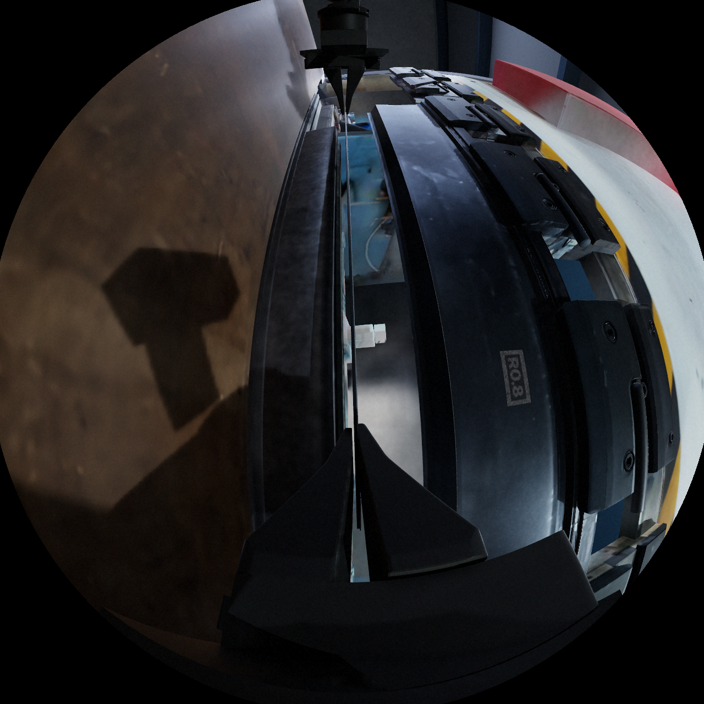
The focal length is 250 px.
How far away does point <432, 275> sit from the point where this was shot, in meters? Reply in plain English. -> The depth of point <432, 275> is 0.165 m.
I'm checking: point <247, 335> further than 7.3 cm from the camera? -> Yes.
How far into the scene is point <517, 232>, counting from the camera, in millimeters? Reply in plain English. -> From the lens, point <517, 232> is about 161 mm away.
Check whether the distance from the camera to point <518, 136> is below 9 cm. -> No.
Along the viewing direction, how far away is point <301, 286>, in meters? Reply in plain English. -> The camera is separated from point <301, 286> by 0.160 m.
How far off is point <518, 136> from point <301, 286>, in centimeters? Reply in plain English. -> As the crow flies, point <301, 286> to point <518, 136> is 39.5 cm.
